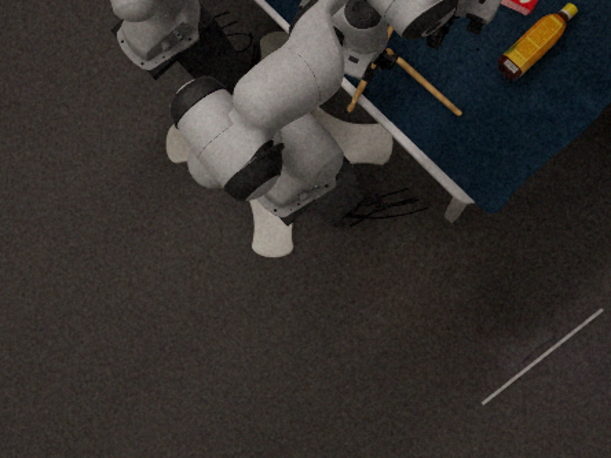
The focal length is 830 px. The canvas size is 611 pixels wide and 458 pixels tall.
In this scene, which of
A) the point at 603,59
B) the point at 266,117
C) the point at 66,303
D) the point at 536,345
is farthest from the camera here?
the point at 66,303

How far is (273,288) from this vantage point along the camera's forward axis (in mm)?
2711

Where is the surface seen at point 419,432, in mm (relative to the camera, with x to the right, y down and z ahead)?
(349, 631, 2622)

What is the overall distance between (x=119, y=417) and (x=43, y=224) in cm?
71.1

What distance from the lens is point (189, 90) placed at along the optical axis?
130.4 cm

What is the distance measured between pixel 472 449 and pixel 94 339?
126.8cm

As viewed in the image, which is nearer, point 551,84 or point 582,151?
point 551,84

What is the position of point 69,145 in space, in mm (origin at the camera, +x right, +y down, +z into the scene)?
(-820, -292, 2834)

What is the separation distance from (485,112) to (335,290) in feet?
3.012

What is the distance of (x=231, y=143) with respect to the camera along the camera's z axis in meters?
1.289

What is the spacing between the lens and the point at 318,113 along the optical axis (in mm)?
2722

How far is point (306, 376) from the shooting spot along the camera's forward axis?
2675mm

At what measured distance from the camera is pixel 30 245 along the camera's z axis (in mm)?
2819

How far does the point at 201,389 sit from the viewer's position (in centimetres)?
270.9

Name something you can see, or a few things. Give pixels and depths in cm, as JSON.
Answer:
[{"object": "yellow drink bottle", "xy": [545, 30], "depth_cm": 190.0}]

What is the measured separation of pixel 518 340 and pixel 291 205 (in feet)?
3.338

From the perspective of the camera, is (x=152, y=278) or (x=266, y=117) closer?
(x=266, y=117)

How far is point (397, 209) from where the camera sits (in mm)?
2689
